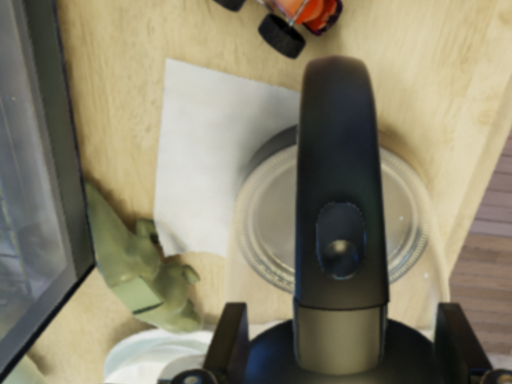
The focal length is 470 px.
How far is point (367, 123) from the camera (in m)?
0.204
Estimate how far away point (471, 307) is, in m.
1.761
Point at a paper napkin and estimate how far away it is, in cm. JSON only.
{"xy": [209, 102], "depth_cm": 33.4}
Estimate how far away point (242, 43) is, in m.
0.311
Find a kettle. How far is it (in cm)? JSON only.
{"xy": [329, 373], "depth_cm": 21.2}
